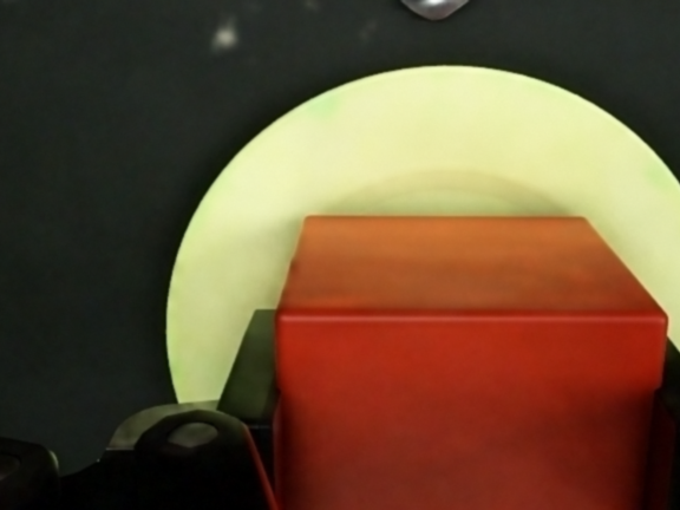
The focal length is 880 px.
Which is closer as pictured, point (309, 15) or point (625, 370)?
point (625, 370)

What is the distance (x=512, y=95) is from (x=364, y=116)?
0.02 meters

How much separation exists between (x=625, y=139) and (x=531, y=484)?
0.06 meters

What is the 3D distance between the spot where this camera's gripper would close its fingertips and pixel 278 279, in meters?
0.03

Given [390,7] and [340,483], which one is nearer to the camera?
[340,483]

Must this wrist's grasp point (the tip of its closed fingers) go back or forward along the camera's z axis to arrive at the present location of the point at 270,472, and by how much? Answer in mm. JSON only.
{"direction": "back", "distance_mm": 38}

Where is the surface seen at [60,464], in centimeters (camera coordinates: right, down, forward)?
(-5.3, 4.0, 17.0)

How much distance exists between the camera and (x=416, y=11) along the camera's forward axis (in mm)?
139

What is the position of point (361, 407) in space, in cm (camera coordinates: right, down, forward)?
(0.3, 1.9, 10.7)

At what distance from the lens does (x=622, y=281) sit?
0.369 feet

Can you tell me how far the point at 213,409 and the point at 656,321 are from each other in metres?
0.05

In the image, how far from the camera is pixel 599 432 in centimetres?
10.7

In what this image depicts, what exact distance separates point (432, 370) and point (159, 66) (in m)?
0.07

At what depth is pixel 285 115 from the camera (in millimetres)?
142

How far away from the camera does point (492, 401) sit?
10.6 centimetres

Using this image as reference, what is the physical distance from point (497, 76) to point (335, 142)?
28mm

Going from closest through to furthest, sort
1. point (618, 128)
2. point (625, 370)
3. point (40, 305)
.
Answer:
point (625, 370), point (618, 128), point (40, 305)

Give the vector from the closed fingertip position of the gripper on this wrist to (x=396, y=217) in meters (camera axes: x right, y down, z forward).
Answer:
(-0.008, -0.023, 0.005)

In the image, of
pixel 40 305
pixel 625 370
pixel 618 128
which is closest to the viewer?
pixel 625 370

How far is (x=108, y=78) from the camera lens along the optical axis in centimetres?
14.7

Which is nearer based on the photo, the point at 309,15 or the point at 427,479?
the point at 427,479

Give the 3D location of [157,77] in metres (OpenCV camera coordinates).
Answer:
(-0.030, -0.029, 0.147)

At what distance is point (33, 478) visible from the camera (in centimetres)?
8.4

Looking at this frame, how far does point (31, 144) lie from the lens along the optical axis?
0.495ft

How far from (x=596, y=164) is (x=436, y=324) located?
0.05 meters

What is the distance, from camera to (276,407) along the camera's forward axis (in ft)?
0.34

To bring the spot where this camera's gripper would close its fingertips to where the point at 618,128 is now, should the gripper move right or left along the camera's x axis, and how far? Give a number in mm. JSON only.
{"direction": "right", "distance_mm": 27}
